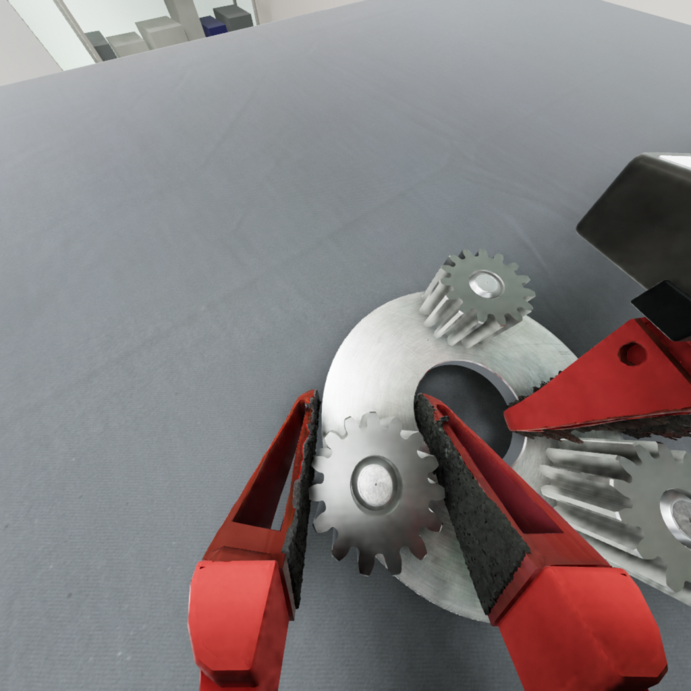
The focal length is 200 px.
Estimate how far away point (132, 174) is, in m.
0.20
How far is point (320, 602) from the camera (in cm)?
9.2
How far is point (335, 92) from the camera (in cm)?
26.3
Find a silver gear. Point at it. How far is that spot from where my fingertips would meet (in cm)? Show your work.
Where the fingertips would meet: at (367, 405), depth ≈ 10.0 cm
Silver gear: at (455, 316), depth ≈ 8.8 cm
Ahead = object depth − fingertip depth = 8.8 − 10.0 = -1.2 cm
Right of the fingertips ≈ 3.7 cm
Down from the fingertips ≈ -4.1 cm
Straight-line distance = √(ahead² + right² + down²) = √((-1.2)² + 3.7² + (-4.1)²) = 5.7 cm
